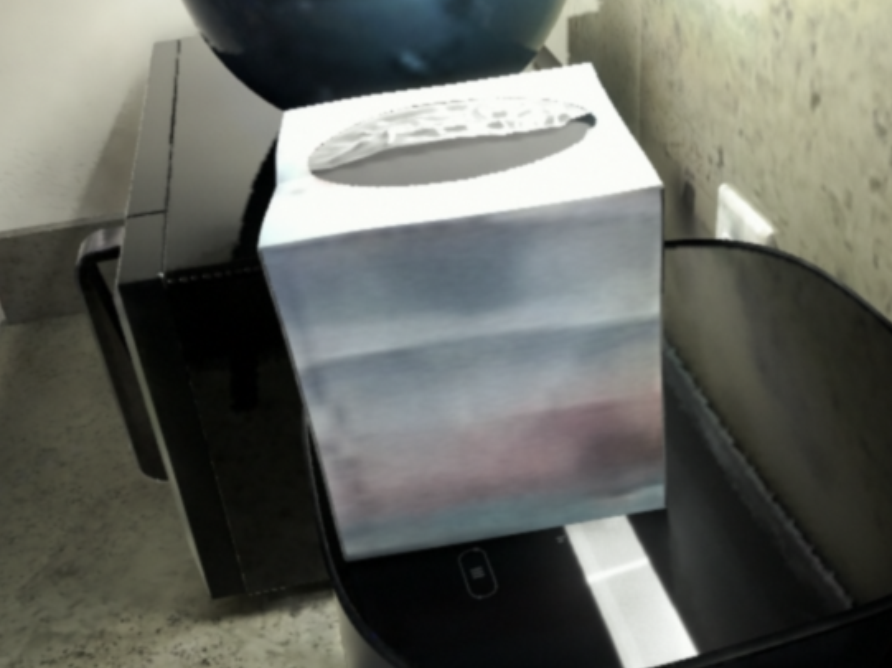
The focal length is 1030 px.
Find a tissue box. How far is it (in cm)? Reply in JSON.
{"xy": [419, 266], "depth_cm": 31.0}
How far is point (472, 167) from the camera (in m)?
0.334
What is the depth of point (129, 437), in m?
0.759
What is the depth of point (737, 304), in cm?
47.8
